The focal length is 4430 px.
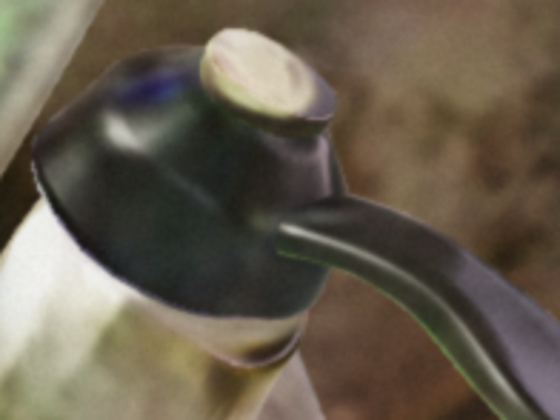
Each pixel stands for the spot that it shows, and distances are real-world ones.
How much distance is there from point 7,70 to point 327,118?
0.07 m

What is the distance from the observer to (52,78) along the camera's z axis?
56.3cm

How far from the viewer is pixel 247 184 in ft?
1.97

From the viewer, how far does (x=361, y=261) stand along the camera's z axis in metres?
0.59

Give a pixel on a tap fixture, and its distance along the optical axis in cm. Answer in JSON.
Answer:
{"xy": [187, 138], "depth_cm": 60.2}

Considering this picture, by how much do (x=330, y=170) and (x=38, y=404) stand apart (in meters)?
0.05

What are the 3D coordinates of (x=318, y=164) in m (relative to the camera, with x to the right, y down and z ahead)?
(0.005, -0.006, 0.608)

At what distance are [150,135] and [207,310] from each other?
25mm

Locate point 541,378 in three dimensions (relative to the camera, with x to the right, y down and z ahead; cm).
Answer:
(3.4, 2.2, 58.1)

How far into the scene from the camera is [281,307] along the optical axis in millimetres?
612

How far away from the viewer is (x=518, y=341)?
58.4 centimetres

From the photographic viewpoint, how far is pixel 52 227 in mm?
614

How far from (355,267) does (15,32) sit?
6.6 centimetres

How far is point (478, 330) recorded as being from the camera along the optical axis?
583mm

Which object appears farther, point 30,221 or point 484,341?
point 30,221

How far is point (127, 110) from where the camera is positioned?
0.61 meters
